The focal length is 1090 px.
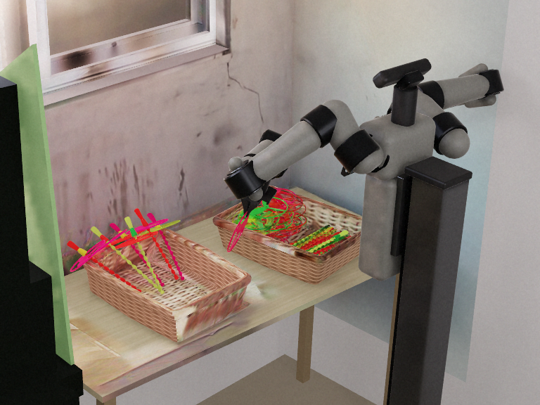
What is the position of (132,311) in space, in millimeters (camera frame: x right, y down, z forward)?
(-367, 290, 2910)

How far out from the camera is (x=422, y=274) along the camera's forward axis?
2.71 meters

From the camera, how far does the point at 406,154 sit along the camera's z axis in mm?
2671

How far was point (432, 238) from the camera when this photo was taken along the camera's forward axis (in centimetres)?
265.0

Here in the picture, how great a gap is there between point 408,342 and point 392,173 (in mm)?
463

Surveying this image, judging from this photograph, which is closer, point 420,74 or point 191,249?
point 420,74

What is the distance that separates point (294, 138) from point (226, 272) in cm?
60.0

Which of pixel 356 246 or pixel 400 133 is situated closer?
pixel 400 133

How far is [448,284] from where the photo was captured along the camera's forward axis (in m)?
2.74

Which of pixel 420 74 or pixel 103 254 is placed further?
pixel 103 254

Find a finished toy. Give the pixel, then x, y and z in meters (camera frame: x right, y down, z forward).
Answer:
(88,256), at (-0.501, 0.150, 3.005)

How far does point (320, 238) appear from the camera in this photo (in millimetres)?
3329

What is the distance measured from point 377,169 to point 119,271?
898 millimetres

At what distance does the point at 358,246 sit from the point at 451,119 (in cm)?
64.0

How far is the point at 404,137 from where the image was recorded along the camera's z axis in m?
2.64

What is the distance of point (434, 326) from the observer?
2767 millimetres

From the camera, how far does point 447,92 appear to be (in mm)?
2865

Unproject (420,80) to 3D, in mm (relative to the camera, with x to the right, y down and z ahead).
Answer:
(361, -293, 2623)
